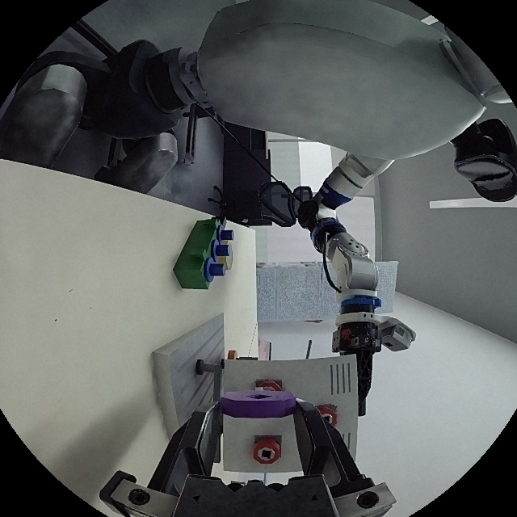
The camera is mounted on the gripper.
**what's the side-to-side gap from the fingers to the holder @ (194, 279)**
left by 6 centimeters

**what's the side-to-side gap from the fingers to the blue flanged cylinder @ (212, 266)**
left by 4 centimeters

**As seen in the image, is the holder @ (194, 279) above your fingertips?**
yes

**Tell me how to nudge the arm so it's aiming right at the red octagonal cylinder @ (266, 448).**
right by 1 centimeter / down by 7 centimeters

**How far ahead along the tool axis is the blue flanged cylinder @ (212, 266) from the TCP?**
7 centimeters

